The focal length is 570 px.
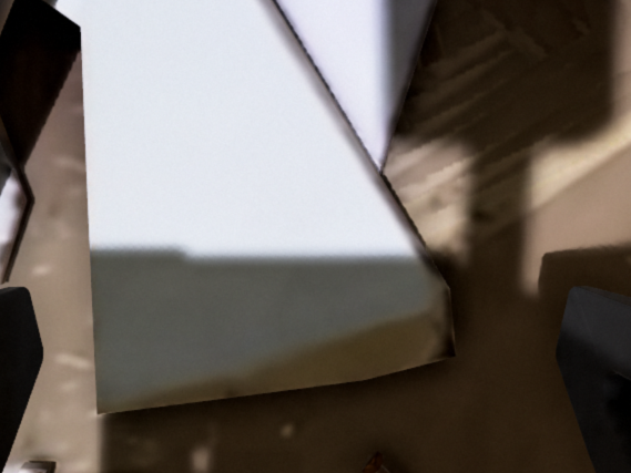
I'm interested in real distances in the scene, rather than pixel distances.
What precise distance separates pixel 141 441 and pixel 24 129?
73 millimetres

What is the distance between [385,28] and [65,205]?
2.98 inches

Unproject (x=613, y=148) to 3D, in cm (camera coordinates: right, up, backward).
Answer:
(6.3, 1.9, -12.1)

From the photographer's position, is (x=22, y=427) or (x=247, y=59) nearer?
(x=247, y=59)

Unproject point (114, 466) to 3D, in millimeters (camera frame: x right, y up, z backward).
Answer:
(-46, -52, -130)

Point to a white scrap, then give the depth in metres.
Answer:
(179, 80), 0.106 metres

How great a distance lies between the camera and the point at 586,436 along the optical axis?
0.087m

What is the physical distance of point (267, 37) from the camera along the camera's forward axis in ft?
0.345

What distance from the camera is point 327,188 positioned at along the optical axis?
0.112 m

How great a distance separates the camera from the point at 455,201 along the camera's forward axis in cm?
12.2

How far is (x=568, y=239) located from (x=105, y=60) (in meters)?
0.101

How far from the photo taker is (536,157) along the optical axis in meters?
0.121

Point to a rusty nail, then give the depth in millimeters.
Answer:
(380, 471), 127 millimeters

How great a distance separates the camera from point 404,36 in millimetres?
113

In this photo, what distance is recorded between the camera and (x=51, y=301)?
12.3cm

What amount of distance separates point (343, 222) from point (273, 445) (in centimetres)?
5.5

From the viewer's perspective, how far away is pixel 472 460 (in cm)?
13.2
